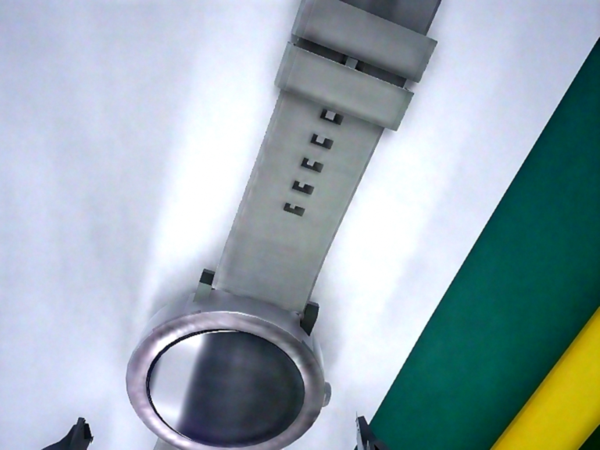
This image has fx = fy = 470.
[INFO] point-to-point distance the grey watch at [273, 380]–the spot at pixel [83, 448]: 46 millimeters.
[INFO] the spot at pixel [80, 234] → the spot at pixel [148, 173] length: 23 millimeters.
[INFO] the grey watch at [273, 380] z distance from camera: 108 millimeters.
[INFO] 3D dist the spot at pixel [363, 68] to the spot at pixel [576, 68]: 42 millimeters.
[INFO] the spot at pixel [576, 68] range from camera: 92 millimeters.
[INFO] the spot at pixel [148, 173] camera distance: 101 millimeters.
